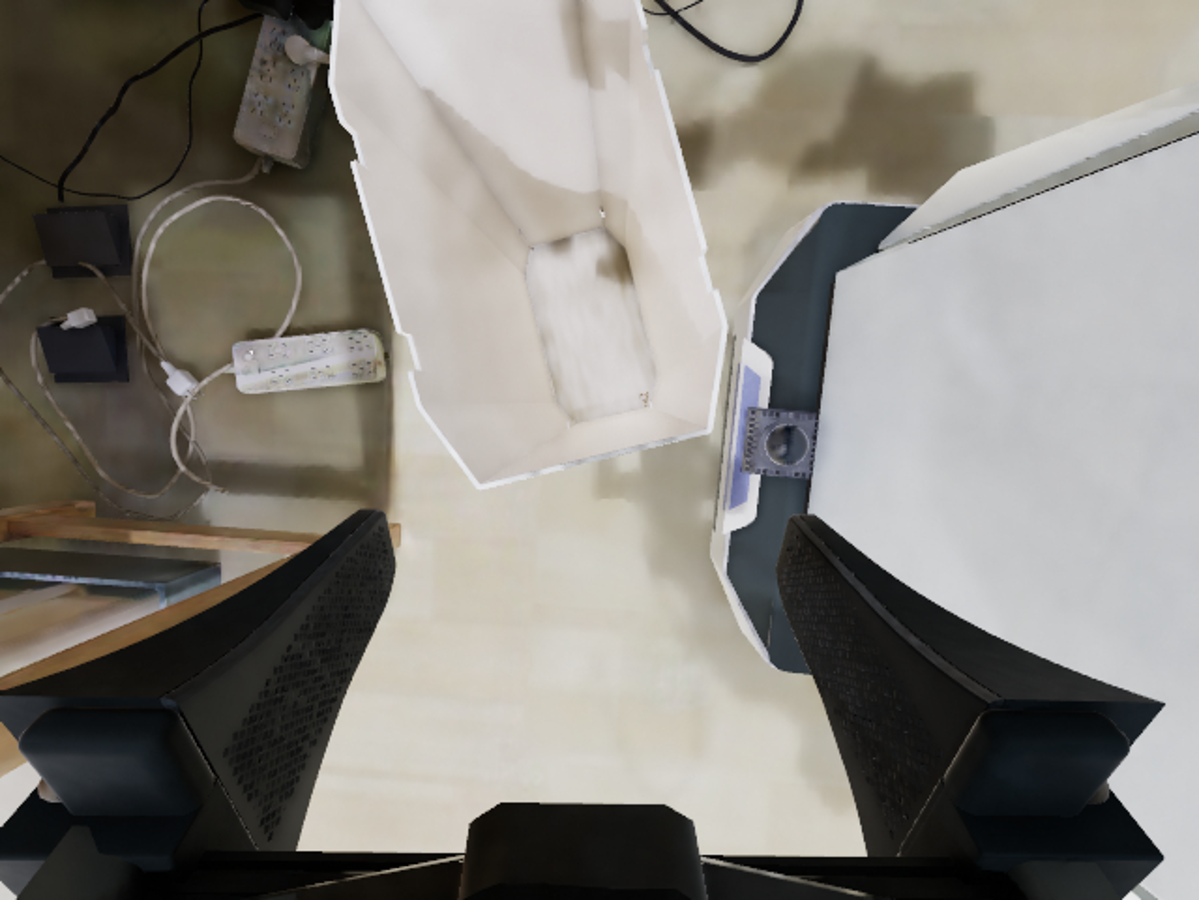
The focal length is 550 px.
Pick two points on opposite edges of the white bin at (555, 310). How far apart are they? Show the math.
Real size: about 18.7 cm
Opposite edges: (376, 256), (687, 172)
Apparent size = sqrt((687 - 376)^2 + (256 - 172)^2) = 322 px
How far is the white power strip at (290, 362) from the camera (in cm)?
76.3
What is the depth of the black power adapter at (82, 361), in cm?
82.5
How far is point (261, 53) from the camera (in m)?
0.736
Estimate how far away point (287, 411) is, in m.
0.804
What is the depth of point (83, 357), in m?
0.796
